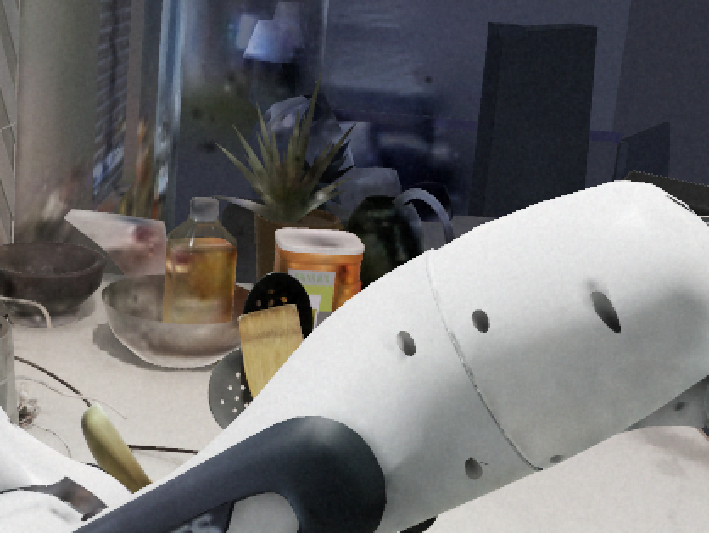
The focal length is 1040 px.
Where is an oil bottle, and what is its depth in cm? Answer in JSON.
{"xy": [211, 279], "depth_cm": 160.6}
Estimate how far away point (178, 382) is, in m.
1.553
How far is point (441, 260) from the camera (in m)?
0.460
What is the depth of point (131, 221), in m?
1.964
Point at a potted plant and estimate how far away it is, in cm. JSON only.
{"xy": [297, 204], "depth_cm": 190.6}
